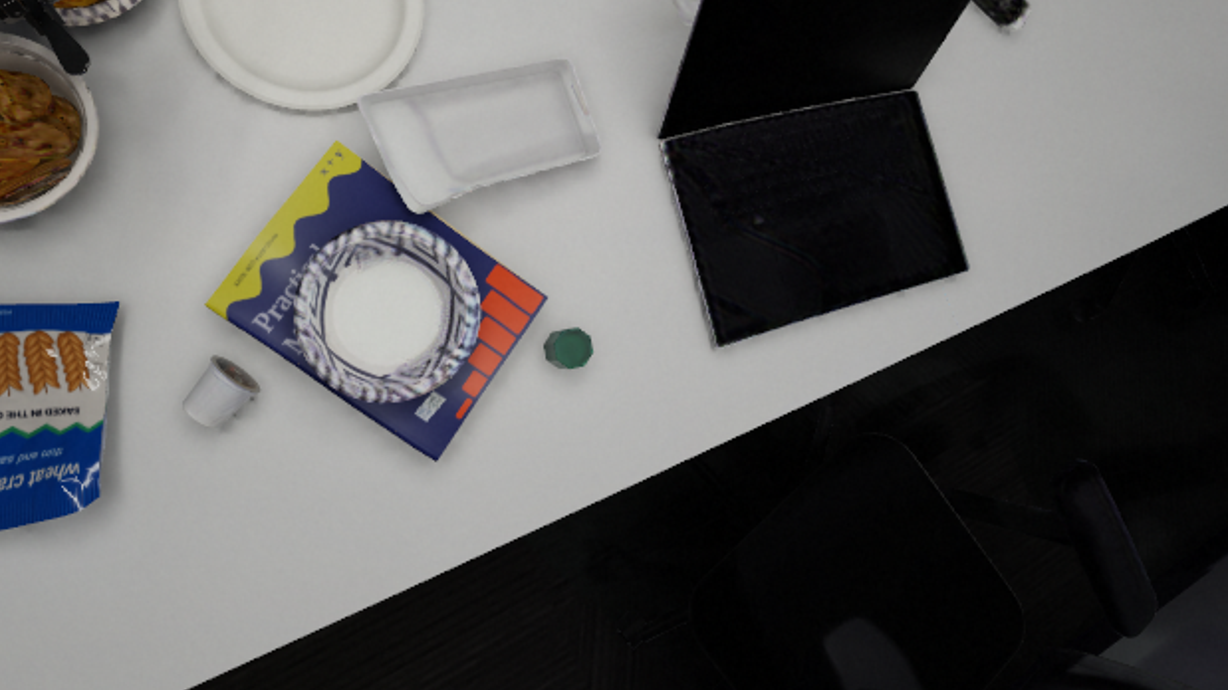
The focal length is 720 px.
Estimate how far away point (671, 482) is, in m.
1.509
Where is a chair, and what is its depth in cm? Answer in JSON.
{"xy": [814, 593], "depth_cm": 108.6}
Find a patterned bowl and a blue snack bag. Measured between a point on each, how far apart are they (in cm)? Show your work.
Patterned bowl: pixel (362, 292), depth ≈ 63.0 cm
Blue snack bag: pixel (0, 445), depth ≈ 56.5 cm
Difference across the image ≈ 29.2 cm
Depth difference = 63.0 - 56.5 = 6.5 cm
Straight-line distance = √(difference across the image² + depth difference²) = √(29.2² + 6.5²) = 29.9 cm
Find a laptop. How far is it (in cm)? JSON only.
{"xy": [756, 248], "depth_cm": 78.1}
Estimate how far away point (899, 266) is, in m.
0.827
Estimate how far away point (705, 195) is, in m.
0.774
